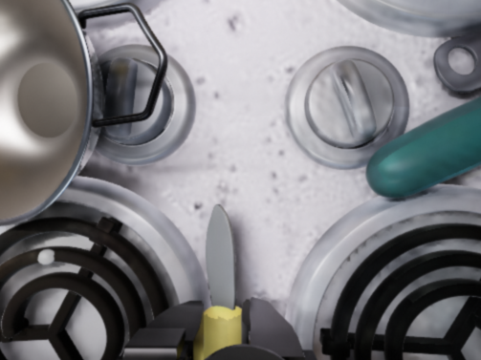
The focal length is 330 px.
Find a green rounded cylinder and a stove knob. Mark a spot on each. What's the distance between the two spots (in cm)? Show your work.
Green rounded cylinder: pixel (442, 147), depth ≈ 12.5 cm
Stove knob: pixel (338, 116), depth ≈ 13.9 cm
Offset across the image ≈ 3.8 cm
Depth offset = 13.9 - 12.5 = 1.4 cm
Total distance = √(offset across the image² + depth offset²) = √(3.8² + 1.4²) = 4.0 cm
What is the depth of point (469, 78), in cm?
14.3
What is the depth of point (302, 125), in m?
0.146
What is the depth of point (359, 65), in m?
0.138
